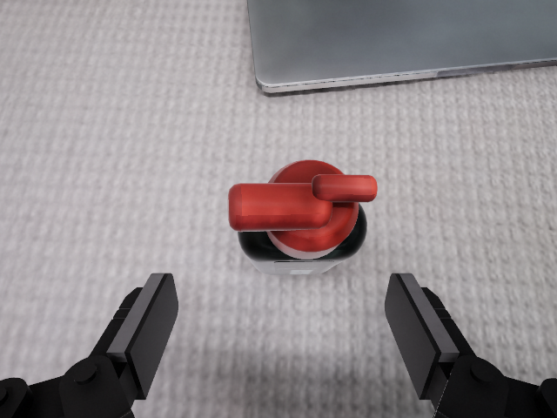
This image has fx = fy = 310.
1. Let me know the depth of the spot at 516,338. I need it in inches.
6.7in
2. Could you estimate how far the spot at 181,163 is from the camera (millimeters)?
203mm
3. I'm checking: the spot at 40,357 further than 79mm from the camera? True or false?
True
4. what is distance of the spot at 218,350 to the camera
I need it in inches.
6.7in
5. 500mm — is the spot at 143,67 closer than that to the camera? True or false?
True
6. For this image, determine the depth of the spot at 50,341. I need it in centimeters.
17.3cm
